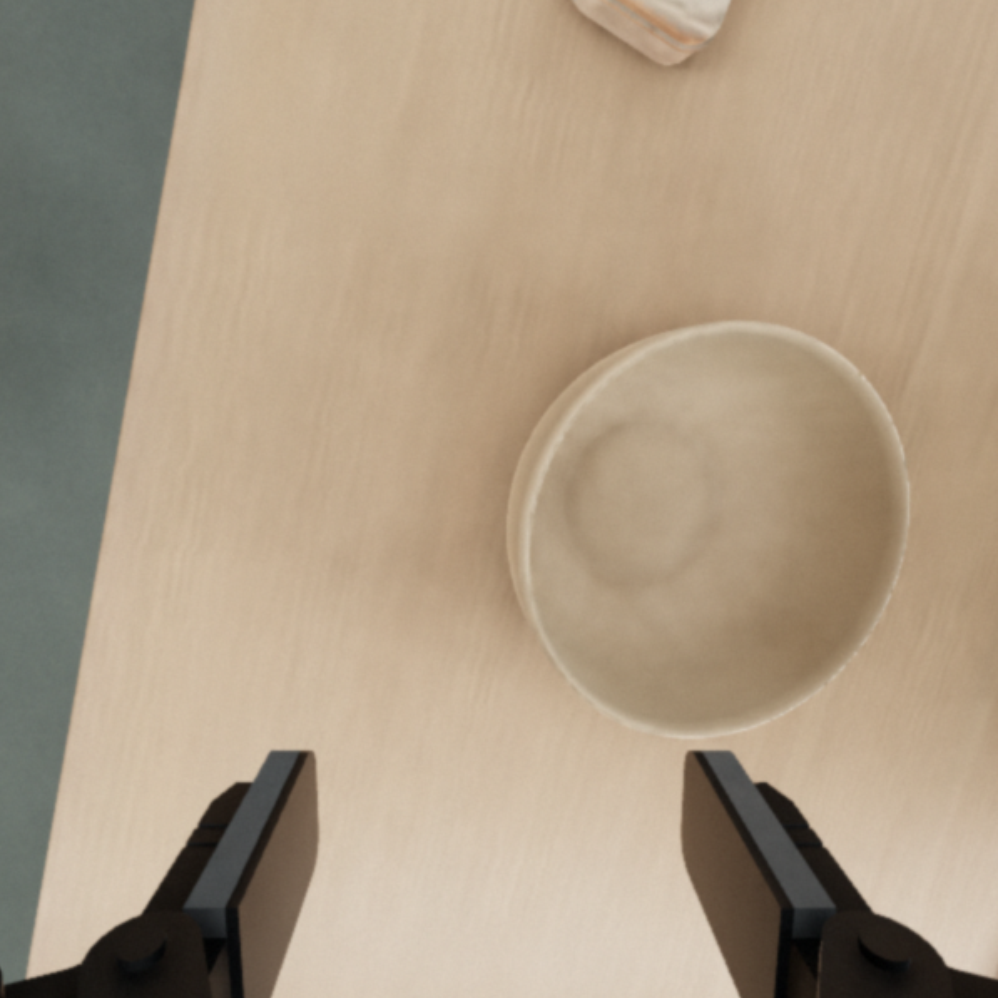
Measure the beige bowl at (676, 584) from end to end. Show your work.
Physical span ~ 10.0 cm
Edge pixels: (526, 619), (897, 433)
Span in the image = sqrt((897 - 526)**2 + (619 - 433)**2) = 415 px
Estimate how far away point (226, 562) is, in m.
0.19
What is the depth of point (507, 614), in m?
0.21
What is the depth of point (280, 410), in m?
0.18
